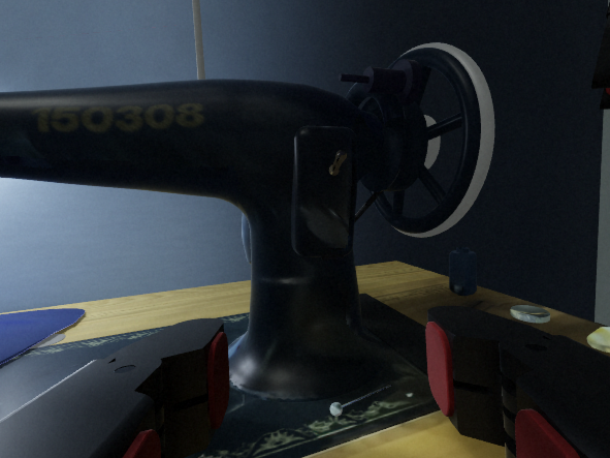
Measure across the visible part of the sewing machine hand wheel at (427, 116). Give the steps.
True size ≈ 13.2 cm
Edge pixels: (426, 236), (429, 43)
Size in pixels = √((429 - 426)² + (236 - 43)²) = 193 px
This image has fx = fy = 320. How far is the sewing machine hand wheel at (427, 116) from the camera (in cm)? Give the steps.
Depth = focal length · true size / size in pixels = 320 · 13.2 / 193 = 21.9 cm
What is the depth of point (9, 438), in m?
0.07
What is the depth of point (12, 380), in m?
0.20
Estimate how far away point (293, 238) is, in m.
0.19
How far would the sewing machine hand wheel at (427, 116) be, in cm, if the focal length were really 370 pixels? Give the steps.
Depth = focal length · true size / size in pixels = 370 · 13.2 / 193 = 25.3 cm
